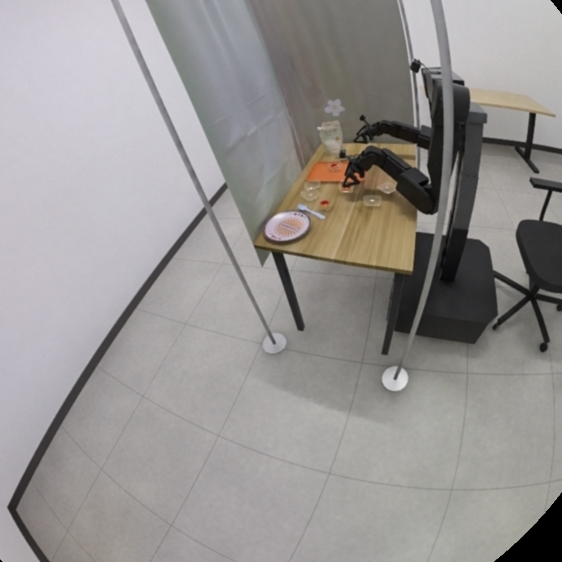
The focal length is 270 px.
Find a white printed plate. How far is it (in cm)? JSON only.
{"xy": [284, 223], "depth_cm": 109.9}
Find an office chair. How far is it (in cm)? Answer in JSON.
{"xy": [542, 234], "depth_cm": 81.9}
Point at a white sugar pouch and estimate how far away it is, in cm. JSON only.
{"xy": [332, 136], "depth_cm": 138.5}
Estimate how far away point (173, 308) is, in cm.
201.1
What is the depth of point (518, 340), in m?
0.927
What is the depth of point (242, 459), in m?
1.073
